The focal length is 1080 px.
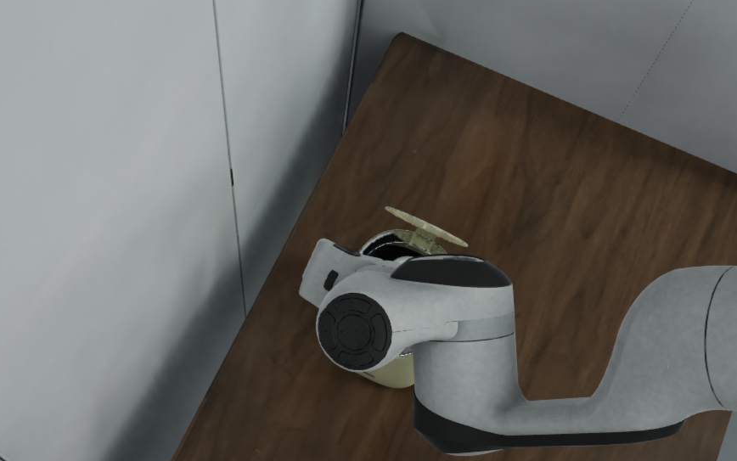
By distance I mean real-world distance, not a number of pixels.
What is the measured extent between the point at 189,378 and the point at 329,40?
0.54 meters

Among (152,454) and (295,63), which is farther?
(152,454)

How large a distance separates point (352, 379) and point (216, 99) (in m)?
0.44

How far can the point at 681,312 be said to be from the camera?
81.6 cm

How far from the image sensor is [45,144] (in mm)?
743

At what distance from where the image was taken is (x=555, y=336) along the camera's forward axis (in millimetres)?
1378

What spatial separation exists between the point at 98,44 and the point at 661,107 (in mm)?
889

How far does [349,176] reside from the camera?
1438mm

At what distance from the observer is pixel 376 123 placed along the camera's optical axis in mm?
1471

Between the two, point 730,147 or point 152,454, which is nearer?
point 730,147

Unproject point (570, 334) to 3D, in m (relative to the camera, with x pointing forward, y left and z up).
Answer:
(1.380, -0.254, -0.131)

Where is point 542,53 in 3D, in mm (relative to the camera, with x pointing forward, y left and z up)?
(1435, -229, 233)

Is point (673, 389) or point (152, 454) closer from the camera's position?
point (673, 389)

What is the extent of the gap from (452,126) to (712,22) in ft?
1.23

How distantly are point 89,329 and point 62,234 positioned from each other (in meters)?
0.21

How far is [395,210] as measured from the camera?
1166 millimetres

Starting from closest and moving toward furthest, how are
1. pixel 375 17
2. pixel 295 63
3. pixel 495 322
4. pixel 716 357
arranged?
1. pixel 716 357
2. pixel 495 322
3. pixel 295 63
4. pixel 375 17

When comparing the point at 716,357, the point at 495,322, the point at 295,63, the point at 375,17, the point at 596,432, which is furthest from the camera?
the point at 375,17

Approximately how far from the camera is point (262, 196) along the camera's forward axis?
1.45 m

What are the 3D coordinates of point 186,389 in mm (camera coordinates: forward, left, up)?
(1596, 270, -235)

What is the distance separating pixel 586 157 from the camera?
4.846 ft

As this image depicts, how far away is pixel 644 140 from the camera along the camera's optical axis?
4.902 ft

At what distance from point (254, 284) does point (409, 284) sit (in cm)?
73.1
